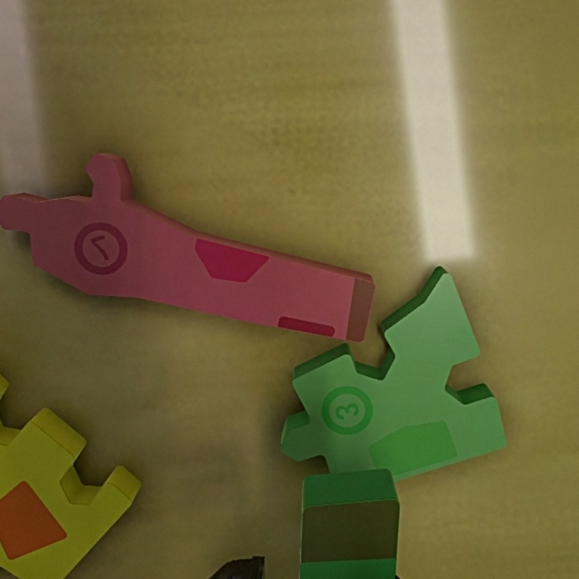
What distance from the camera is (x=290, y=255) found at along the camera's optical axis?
124mm

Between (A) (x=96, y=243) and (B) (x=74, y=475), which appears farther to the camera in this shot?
(B) (x=74, y=475)

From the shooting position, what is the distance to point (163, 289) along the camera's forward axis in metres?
0.120

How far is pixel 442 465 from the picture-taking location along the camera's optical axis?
12.7cm

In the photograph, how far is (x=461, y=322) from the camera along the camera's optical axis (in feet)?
0.390

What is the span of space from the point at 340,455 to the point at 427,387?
0.024 m

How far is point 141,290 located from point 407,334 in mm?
57

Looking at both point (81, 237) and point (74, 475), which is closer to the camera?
point (81, 237)

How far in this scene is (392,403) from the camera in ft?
0.407

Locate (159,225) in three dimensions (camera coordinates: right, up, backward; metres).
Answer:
(-0.027, 0.013, -0.117)

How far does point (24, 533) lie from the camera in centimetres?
13.6

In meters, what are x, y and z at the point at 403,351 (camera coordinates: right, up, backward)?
(0.024, -0.013, -0.121)

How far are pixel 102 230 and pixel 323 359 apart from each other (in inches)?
2.15

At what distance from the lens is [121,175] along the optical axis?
115 mm

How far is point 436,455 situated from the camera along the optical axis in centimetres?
12.7

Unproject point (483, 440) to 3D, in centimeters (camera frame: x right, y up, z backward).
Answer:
(4.2, -3.3, -12.5)

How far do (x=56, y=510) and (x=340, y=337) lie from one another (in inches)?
2.97

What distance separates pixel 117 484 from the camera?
0.133m
